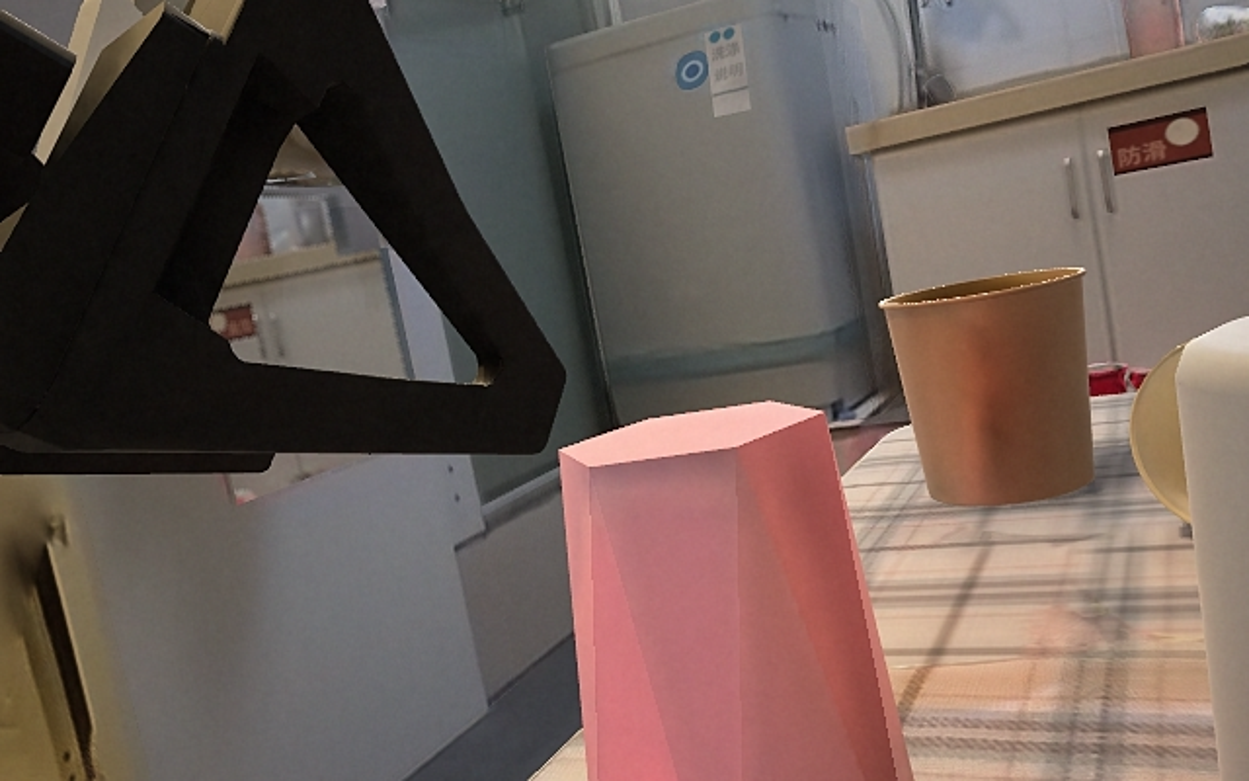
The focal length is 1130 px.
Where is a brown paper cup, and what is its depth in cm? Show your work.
Position in the image: (994, 395)
Edges: (907, 404), (1088, 378)
Size in pixels = √((1088 - 907)² + (404 - 378)²) = 183 px
Physical size ≈ 7.7 cm
Depth = focal length × physical size / size in pixels = 1130 × 7.7 / 183 = 47.5 cm
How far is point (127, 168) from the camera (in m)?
0.112
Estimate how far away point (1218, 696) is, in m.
0.182
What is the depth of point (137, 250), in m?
0.112
